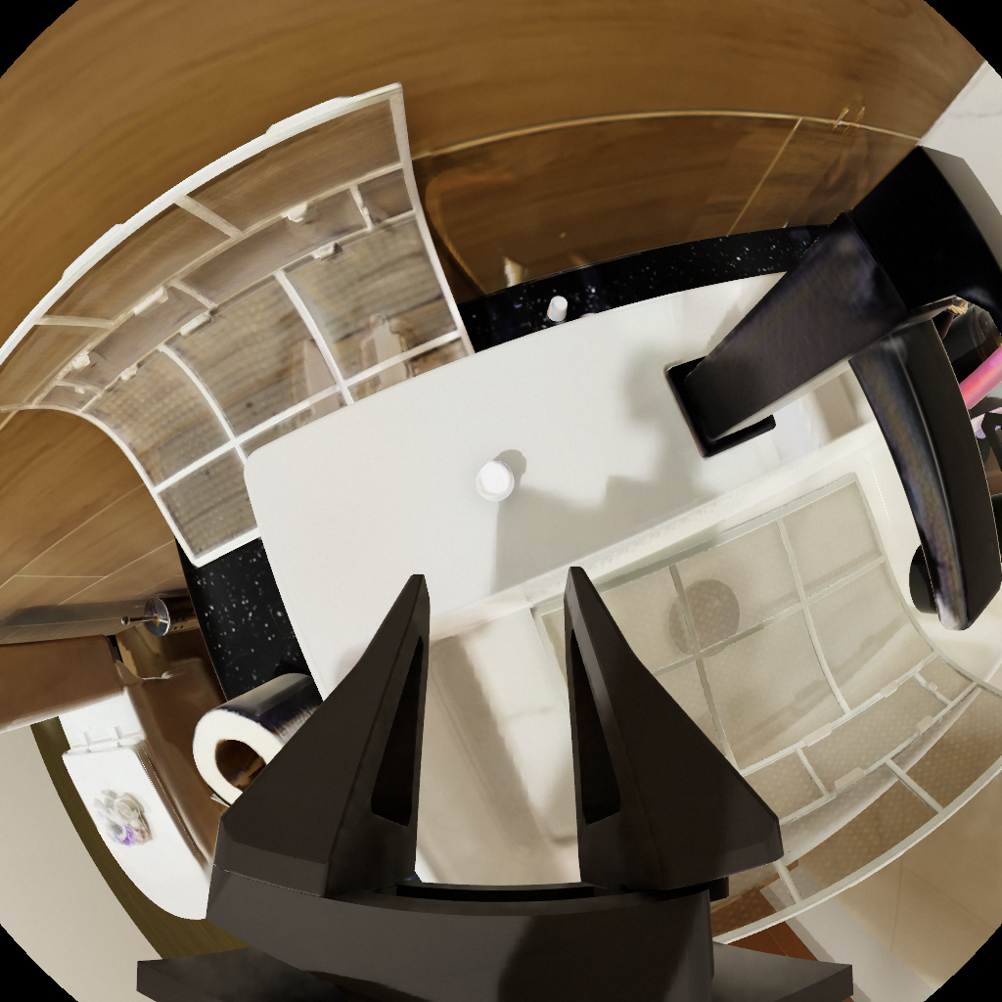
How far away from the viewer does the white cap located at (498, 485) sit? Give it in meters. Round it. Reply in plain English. In camera coordinates, the white cap located at (498, 485) has a depth of 0.16 m.
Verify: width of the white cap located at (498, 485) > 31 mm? no
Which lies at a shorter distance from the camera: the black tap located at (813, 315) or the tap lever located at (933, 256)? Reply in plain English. Comparing the black tap located at (813, 315) and the tap lever located at (933, 256), the smaller distance from the camera belongs to the tap lever.
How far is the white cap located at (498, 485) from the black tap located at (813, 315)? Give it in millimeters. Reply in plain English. The actual distance between the white cap located at (498, 485) and the black tap located at (813, 315) is close to 117 mm.
